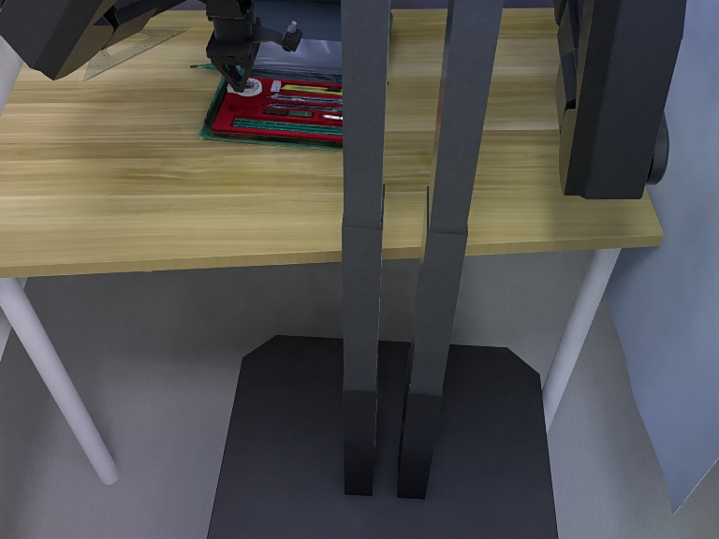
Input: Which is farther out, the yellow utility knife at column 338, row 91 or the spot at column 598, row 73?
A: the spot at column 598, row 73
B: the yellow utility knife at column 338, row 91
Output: B
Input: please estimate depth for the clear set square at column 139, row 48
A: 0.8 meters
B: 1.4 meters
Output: B
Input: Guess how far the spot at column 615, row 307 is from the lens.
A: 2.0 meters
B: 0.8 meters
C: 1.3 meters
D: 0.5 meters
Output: C
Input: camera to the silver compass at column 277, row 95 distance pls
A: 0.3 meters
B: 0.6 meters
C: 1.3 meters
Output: C
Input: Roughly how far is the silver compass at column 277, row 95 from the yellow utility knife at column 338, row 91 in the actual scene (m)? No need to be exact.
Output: 0.1 meters
